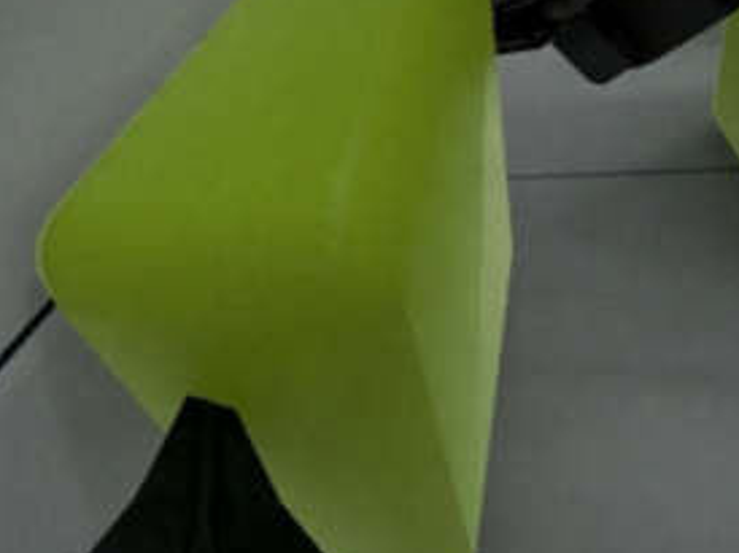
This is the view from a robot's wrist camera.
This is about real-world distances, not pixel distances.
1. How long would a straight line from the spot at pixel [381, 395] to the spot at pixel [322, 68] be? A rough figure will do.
5cm
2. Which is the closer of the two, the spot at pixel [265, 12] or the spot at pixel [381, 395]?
The spot at pixel [381, 395]
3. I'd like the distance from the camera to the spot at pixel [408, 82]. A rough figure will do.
9cm
